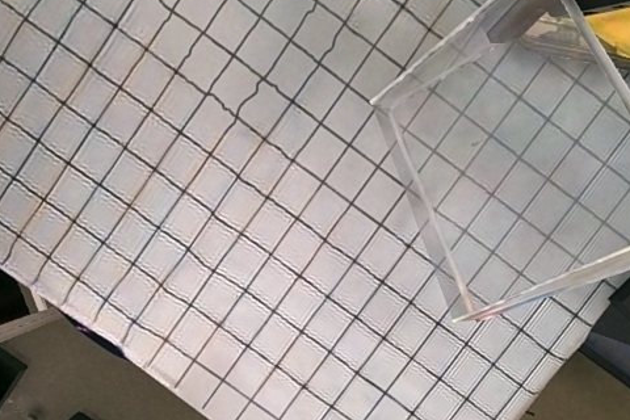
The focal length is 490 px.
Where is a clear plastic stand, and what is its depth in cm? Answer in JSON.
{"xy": [515, 223], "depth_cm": 30.8}
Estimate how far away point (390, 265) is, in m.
0.528
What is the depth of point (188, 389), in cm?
54.2
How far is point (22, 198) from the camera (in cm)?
52.1
